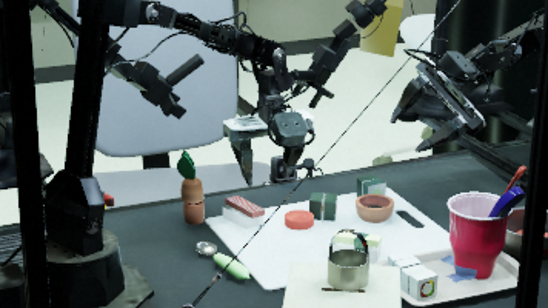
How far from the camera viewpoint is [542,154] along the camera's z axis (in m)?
1.259

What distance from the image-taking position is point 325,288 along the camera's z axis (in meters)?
1.408

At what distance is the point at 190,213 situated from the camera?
5.999ft

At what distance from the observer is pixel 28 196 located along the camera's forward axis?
101.7 cm

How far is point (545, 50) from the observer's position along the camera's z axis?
1227 mm

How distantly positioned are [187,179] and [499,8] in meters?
0.971

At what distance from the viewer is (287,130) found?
167.9cm

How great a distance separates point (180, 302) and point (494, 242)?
0.483m

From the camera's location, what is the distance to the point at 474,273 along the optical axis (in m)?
1.643

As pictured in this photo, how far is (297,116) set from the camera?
1702 mm

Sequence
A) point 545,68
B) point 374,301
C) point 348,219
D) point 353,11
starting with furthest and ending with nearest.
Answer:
1. point 353,11
2. point 348,219
3. point 374,301
4. point 545,68

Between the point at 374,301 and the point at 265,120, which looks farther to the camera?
the point at 265,120

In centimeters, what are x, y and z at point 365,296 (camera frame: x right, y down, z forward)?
(11.9, 18.5, 138.6)

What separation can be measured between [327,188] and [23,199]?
1.033m

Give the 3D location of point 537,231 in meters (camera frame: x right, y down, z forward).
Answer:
(0.325, 0.096, 1.306)

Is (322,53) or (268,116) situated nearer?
(268,116)

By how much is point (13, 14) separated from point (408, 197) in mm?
1126
